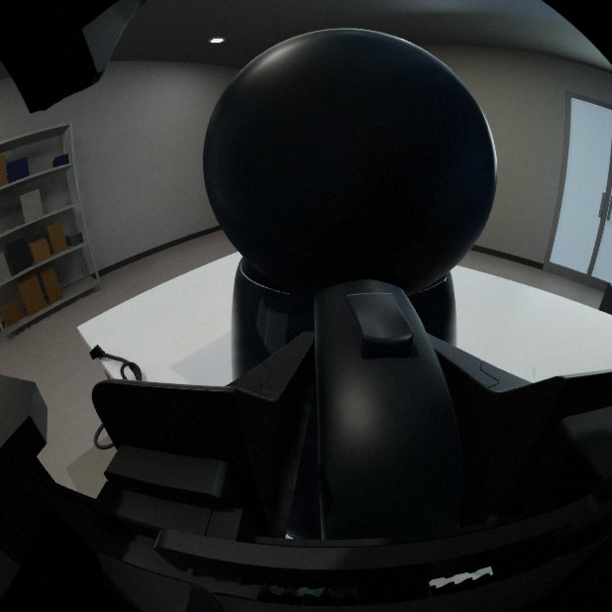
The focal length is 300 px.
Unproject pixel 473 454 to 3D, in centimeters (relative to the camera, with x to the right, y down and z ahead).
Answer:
(4.1, 3.6, 6.0)

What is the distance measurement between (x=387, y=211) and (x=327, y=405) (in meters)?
0.064

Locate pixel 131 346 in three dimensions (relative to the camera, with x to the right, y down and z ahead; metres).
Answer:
(-0.312, 0.066, 0.473)

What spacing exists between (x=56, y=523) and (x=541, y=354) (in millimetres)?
569

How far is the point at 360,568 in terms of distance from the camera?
0.080ft

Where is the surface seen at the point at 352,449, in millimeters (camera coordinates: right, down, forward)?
(10, 31, 61)

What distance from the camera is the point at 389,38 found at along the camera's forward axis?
78 millimetres

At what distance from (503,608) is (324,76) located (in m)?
0.121

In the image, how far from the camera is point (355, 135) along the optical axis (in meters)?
0.084

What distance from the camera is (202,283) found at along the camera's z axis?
0.694 metres

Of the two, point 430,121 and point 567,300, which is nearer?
point 430,121

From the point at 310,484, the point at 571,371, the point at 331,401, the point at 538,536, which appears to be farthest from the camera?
the point at 571,371

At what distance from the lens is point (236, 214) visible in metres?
0.099

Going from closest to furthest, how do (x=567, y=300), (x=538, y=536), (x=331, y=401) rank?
1. (x=538, y=536)
2. (x=331, y=401)
3. (x=567, y=300)

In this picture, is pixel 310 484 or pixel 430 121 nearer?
pixel 430 121

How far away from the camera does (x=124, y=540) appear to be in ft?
0.115

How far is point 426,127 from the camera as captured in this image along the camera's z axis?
0.083 m

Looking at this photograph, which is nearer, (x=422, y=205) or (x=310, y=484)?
(x=422, y=205)

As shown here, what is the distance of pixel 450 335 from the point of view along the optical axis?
13.0 cm

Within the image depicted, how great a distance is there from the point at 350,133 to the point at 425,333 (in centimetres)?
6.7

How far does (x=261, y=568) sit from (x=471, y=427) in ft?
0.195

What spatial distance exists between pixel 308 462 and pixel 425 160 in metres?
0.132

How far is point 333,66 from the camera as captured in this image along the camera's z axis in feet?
0.259
